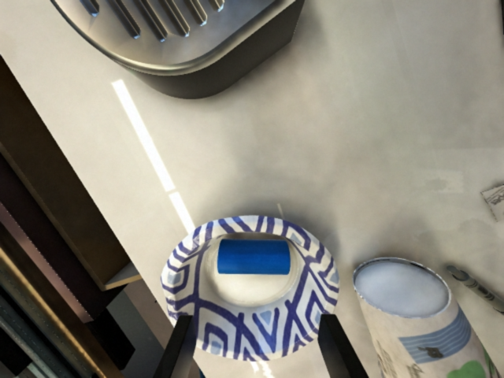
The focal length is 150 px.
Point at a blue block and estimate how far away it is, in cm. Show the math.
Location: (259, 253)
Edges: (217, 256), (290, 257)
Apparent span = sqrt((290 - 217)^2 + (257 - 256)^2) = 73 px
Real span: about 6.1 cm
Depth = focal length * real span / apparent span = 150 * 6.1 / 73 = 12.5 cm
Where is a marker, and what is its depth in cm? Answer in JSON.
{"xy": [472, 283], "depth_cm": 15.1}
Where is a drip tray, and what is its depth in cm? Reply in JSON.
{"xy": [232, 68], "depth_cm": 9.9}
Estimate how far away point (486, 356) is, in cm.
10.3
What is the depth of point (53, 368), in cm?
31.7
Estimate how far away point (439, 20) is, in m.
0.111
